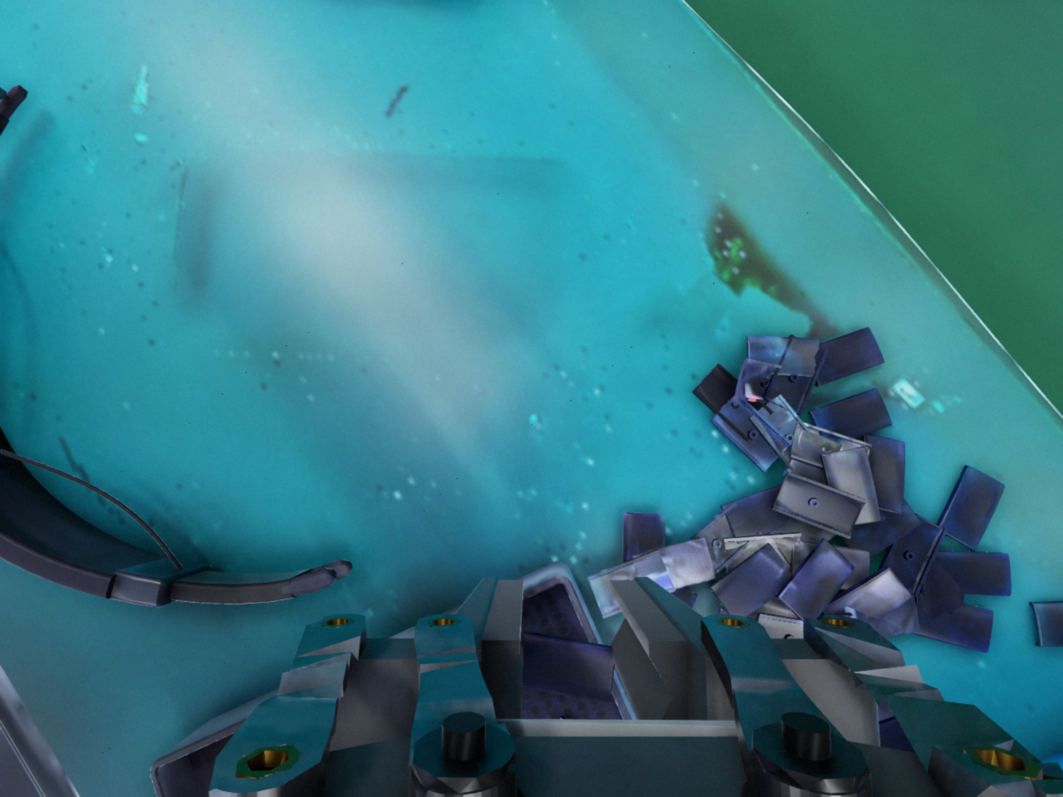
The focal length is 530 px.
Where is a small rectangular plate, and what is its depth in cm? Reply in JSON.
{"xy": [562, 659], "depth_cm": 15.3}
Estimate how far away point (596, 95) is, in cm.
22.3
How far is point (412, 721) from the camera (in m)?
0.092
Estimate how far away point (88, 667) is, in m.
0.199
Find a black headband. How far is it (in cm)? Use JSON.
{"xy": [71, 564], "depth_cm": 17.2}
